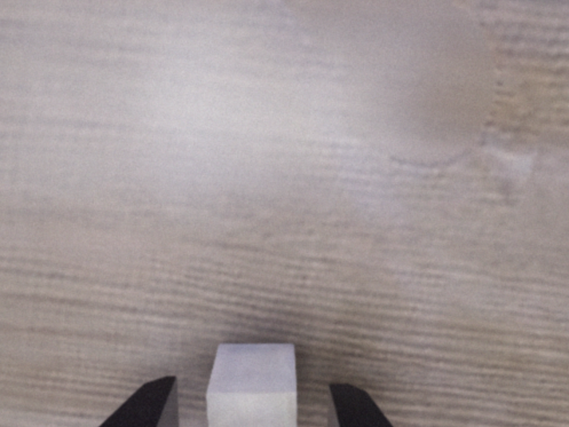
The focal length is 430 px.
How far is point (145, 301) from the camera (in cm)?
16.2
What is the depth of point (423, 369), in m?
0.17
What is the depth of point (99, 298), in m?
0.16
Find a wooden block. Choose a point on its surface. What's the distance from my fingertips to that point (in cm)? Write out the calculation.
Where the fingertips would meet: at (254, 407), depth: about 15.1 cm
Wooden block: at (242, 389), depth: about 13.8 cm
Ahead = object depth - fingertip depth = 13.8 - 15.1 = -1.3 cm
Right of the fingertips: about -0.3 cm
Down from the fingertips: about -1.2 cm
Total distance = sqrt(ahead^2 + right^2 + down^2) = sqrt((-1.3)^2 + (-0.3)^2 + (-1.2)^2) = 1.8 cm
